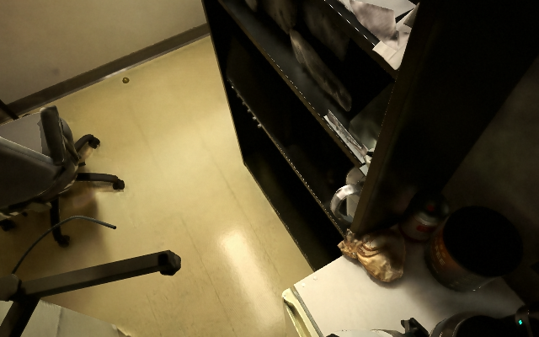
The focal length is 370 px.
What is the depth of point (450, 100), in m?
0.604
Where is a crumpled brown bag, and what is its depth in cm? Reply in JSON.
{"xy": [373, 246], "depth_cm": 95.1}
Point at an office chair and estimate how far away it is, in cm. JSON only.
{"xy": [41, 163], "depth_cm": 136.2}
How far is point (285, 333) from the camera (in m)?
1.686
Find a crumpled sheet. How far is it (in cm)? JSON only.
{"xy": [370, 20], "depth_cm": 56.1}
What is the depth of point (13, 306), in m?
0.529
